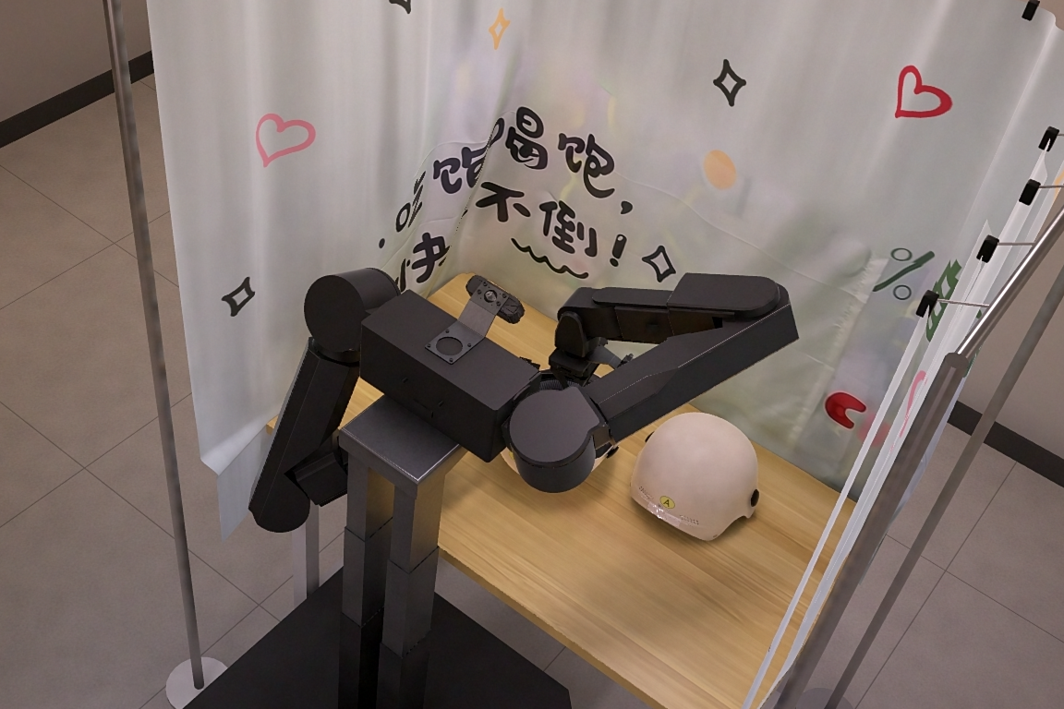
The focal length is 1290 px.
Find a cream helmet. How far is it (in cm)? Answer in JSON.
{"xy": [687, 492], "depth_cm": 223.5}
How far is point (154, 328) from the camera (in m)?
2.014
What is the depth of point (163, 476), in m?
3.183
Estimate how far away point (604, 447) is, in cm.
226.0
